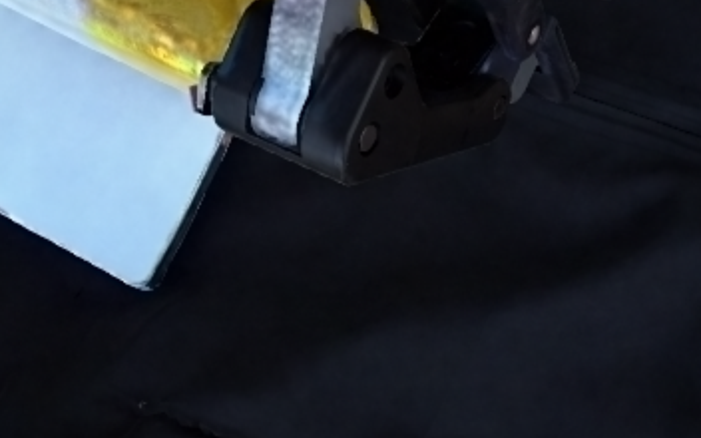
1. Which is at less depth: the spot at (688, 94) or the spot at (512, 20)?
The spot at (512, 20)
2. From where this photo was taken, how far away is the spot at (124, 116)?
37.7 cm
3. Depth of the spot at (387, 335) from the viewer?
30.4 cm
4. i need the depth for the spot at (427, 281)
31.5 cm
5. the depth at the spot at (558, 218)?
31.1 cm
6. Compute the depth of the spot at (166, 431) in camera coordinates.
31.9 cm
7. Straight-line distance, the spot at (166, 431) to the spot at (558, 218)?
15.8 cm
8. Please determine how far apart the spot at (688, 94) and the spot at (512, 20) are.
16.0 cm
